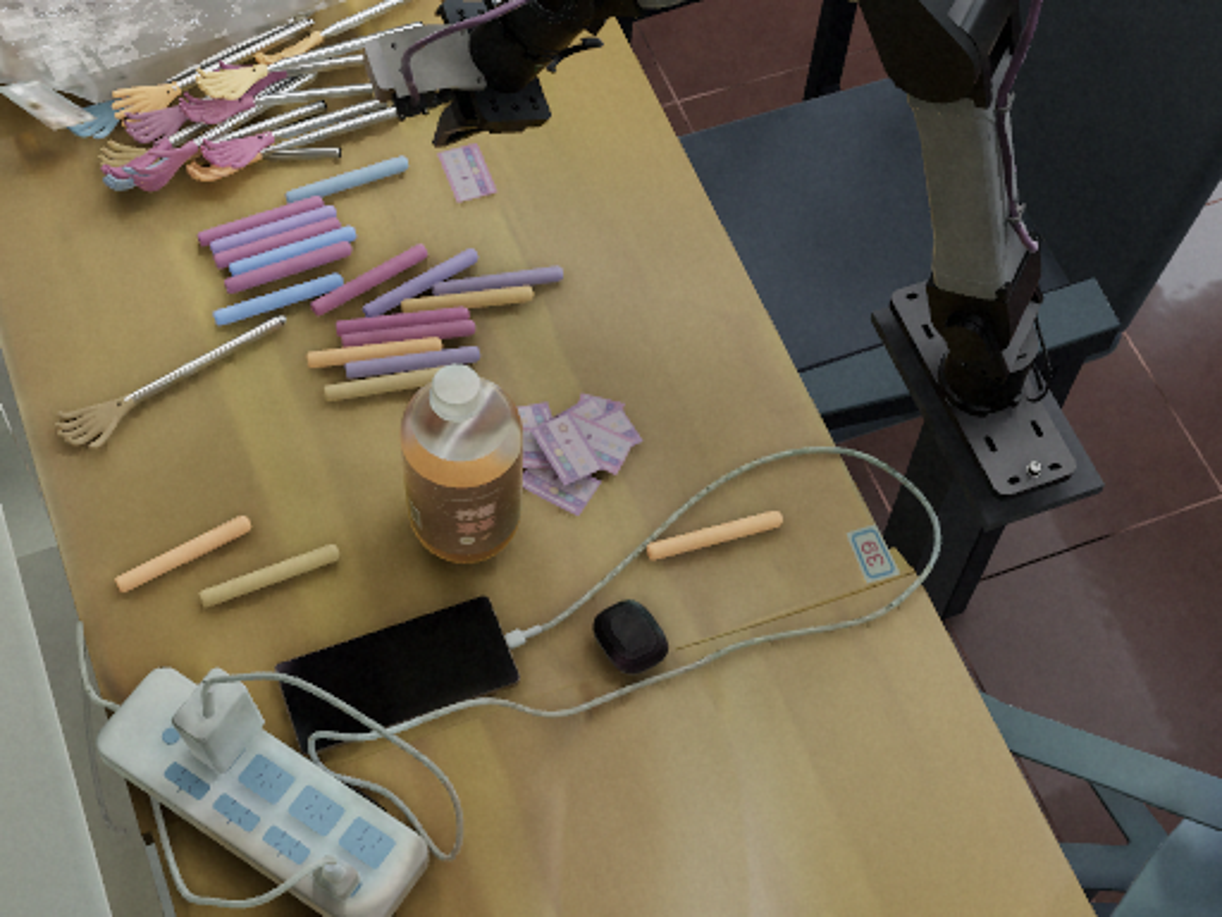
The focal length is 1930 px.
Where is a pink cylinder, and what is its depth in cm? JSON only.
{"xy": [254, 247], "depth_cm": 158.6}
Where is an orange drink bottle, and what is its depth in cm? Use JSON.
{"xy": [452, 485], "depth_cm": 134.4}
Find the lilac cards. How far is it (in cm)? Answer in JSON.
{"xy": [562, 433], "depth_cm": 151.3}
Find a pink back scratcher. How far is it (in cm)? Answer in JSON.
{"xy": [165, 170], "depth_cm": 159.5}
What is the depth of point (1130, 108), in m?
1.81
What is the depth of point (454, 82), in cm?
140.9
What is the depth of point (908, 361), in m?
1.55
